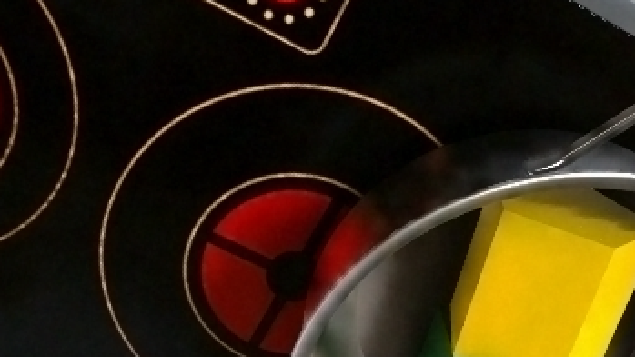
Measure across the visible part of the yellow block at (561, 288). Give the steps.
Real span ≈ 3.9 cm
Opposite edges: (468, 249), (621, 314)
Span in pixels = √((621 − 468)² + (314 − 249)²) = 166 px
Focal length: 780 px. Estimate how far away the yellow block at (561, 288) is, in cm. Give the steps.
Depth = focal length × real span / span in pixels = 780 × 3.9 / 166 = 18.3 cm
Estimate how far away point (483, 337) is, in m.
0.181
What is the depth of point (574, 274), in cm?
16.7
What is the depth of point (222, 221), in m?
0.208
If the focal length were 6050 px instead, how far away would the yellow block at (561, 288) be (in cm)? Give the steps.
Depth = focal length × real span / span in pixels = 6050 × 3.9 / 166 = 142.1 cm
